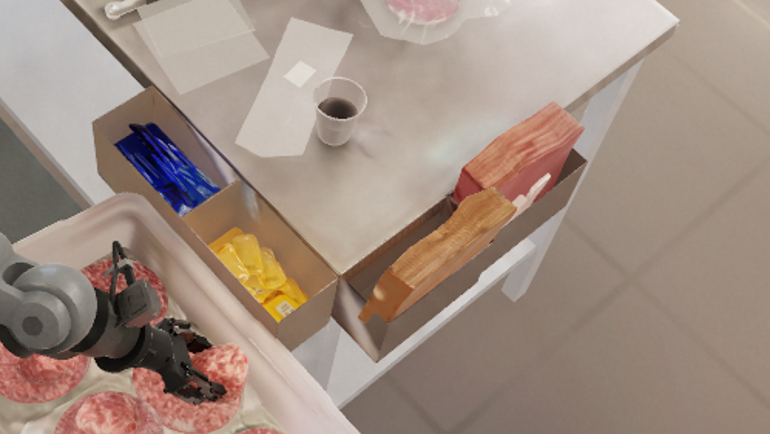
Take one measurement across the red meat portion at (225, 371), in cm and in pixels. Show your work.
Actual size ≈ 7.0 cm
Endpoints: (211, 347), (240, 395)
Size in the image = √((240 − 211)² + (395 − 347)²) = 56 px
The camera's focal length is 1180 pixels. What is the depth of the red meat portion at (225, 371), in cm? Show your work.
Depth = focal length × actual size ÷ size in the image = 1180 × 7.0 ÷ 56 = 147.5 cm
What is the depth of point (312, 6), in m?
1.822
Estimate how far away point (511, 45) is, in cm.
181.7
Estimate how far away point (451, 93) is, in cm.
175.7
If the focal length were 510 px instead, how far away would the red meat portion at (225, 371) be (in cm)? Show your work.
Depth = focal length × actual size ÷ size in the image = 510 × 7.0 ÷ 56 = 63.8 cm
